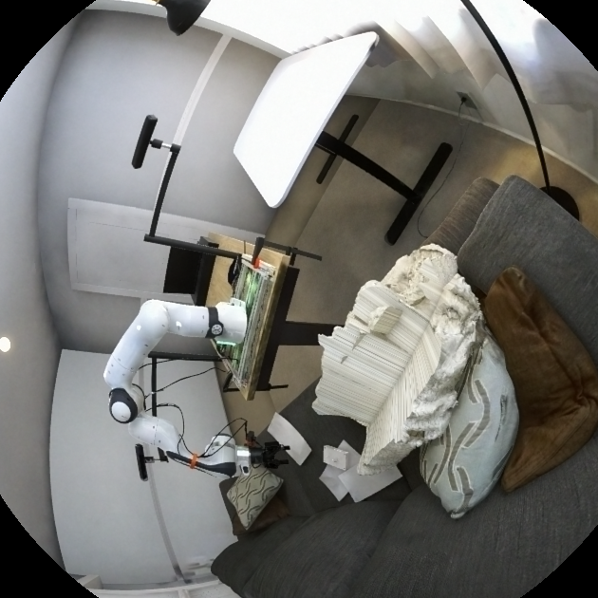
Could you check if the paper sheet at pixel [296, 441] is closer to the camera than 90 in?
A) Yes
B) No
A
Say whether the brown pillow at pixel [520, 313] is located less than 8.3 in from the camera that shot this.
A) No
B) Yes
A
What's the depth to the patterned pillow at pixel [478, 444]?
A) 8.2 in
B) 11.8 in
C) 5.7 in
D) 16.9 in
B
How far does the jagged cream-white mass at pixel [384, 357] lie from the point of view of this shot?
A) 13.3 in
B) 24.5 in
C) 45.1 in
B
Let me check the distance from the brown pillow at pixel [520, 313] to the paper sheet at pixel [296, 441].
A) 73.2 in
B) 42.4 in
B
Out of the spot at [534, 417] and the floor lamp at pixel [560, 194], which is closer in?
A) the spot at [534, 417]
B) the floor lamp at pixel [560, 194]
A
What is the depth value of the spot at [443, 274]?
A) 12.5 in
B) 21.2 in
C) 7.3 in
B
